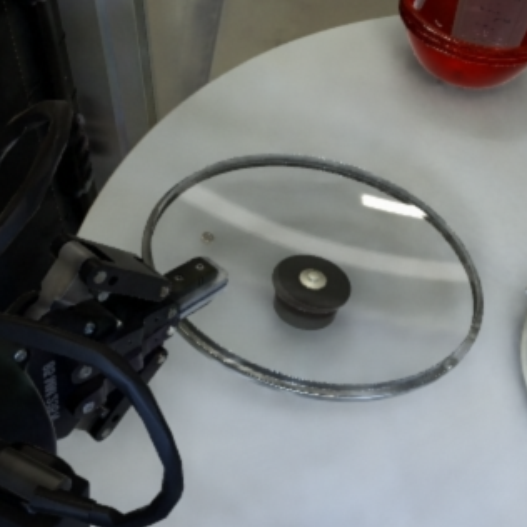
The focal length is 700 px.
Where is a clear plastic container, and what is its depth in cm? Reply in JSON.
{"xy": [507, 12], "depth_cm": 66.9}
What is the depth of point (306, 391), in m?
0.42
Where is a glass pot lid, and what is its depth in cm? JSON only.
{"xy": [404, 279], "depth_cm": 53.3}
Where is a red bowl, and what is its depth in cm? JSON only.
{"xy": [442, 64], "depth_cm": 69.2}
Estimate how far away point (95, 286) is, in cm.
29.1
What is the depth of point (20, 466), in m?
0.19
